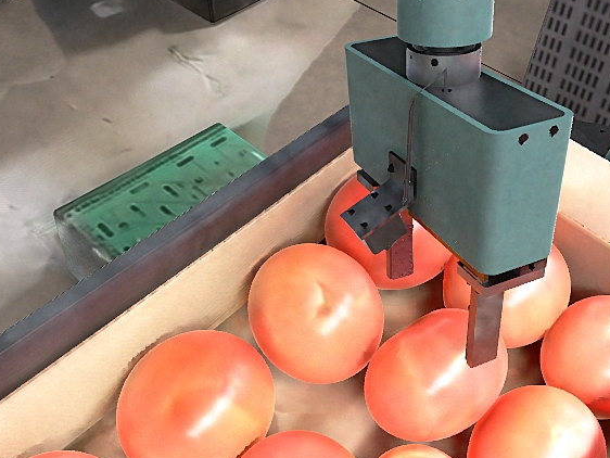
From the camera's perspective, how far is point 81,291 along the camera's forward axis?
402mm

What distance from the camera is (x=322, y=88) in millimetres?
1886

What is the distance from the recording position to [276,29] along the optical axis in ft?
6.744

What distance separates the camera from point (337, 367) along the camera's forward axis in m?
0.453

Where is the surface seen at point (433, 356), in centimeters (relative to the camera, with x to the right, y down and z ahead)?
(8.0, 7.8, 40.9)

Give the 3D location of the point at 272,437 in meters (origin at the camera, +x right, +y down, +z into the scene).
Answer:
(-0.018, 0.125, 0.406)

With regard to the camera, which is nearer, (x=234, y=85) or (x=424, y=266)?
(x=424, y=266)

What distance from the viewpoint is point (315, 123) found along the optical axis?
1789mm

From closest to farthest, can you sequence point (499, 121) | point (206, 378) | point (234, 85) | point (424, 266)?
point (499, 121) < point (206, 378) < point (424, 266) < point (234, 85)

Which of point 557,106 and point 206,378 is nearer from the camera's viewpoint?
point 557,106

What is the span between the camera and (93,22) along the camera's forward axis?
79.64 inches

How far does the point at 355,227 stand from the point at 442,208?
0.166ft

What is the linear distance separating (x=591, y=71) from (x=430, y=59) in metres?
1.476

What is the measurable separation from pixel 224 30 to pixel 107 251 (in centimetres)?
101.1

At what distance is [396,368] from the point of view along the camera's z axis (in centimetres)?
41.3

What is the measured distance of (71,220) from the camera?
1.290 m

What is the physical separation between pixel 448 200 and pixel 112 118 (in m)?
1.559
